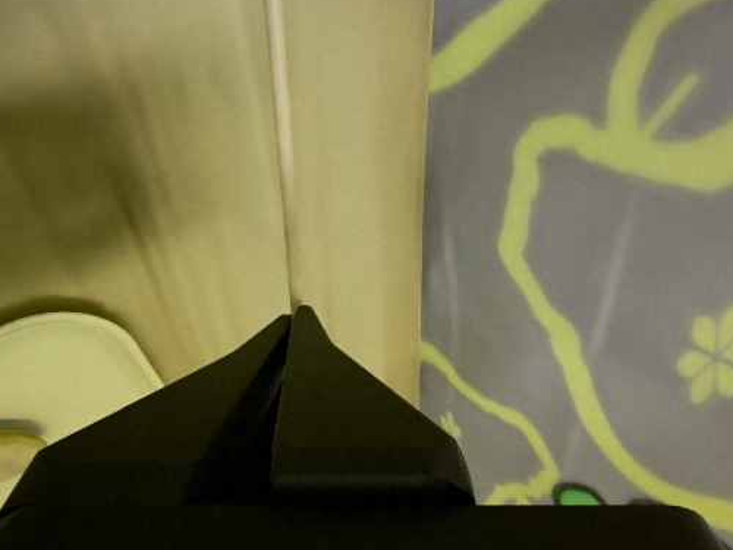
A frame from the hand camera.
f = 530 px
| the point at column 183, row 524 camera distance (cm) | 4.8 |
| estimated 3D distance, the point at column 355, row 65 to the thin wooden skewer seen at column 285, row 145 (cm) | 14.6 |
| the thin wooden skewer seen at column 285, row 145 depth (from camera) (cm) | 9.8 |
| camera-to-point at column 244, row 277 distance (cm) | 25.1 |
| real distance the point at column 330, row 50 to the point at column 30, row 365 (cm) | 17.9 |
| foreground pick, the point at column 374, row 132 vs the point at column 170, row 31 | point at column 170, row 31 |
